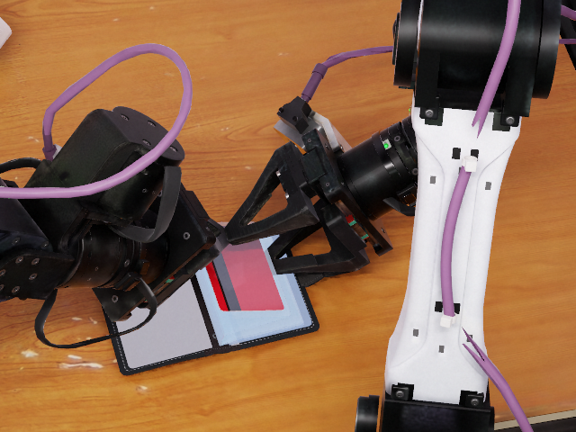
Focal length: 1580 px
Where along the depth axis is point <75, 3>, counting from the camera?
approx. 1.45 m
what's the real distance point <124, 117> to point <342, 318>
approx. 0.29 m
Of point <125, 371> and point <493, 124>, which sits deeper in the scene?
point <125, 371>
